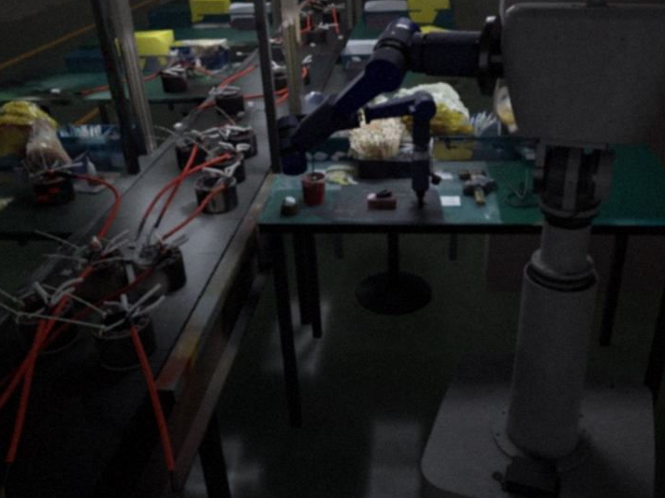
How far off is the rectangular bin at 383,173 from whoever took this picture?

2.07 meters

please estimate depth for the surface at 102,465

1.11 meters

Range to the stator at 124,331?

1.30 meters

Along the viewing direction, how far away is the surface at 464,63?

1.38 meters

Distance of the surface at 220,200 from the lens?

1.91 meters

